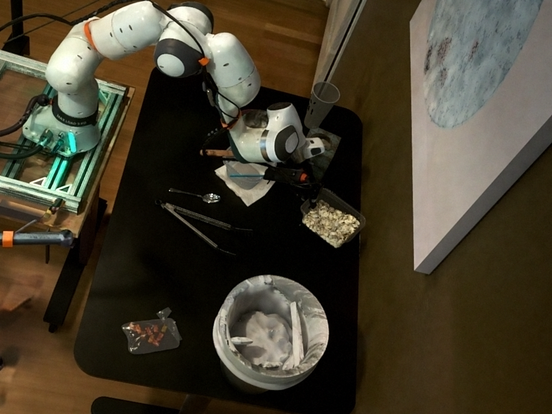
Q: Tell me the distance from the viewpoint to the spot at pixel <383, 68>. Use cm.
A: Close to 254 centimetres.
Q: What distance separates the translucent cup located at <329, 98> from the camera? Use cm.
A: 250 centimetres or so.
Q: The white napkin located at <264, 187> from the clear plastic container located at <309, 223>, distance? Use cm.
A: It comes to 27 centimetres.
